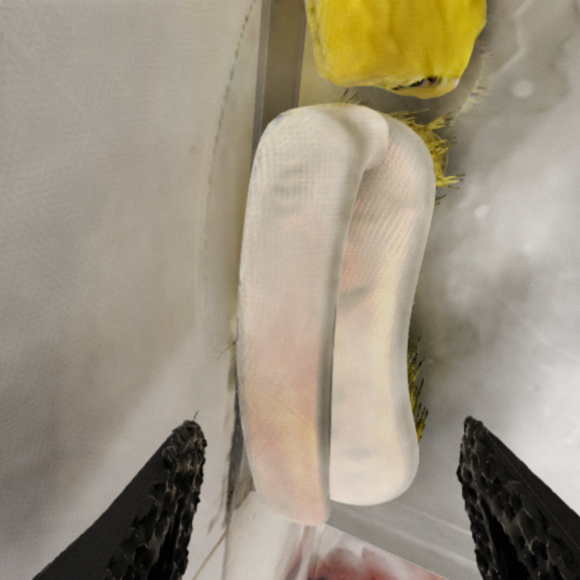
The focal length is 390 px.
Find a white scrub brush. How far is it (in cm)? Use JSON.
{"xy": [327, 271], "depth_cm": 9.3}
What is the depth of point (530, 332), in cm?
14.9
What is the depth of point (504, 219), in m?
0.141
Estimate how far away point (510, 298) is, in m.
0.148
